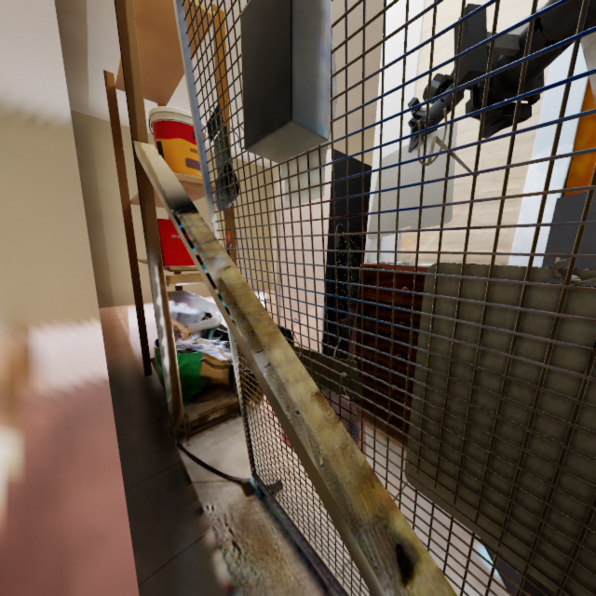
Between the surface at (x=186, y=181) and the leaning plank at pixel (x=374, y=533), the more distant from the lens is the surface at (x=186, y=181).
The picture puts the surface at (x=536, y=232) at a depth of 19.7 cm.
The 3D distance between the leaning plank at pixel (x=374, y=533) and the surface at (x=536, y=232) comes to 33.4 cm.
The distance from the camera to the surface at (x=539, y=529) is 24.6 cm.
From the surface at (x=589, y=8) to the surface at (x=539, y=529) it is 55.1 cm.
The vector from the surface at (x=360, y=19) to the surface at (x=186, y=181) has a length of 201.9 cm.
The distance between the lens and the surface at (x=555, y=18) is 26.7 cm.
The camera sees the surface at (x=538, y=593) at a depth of 61.1 cm.
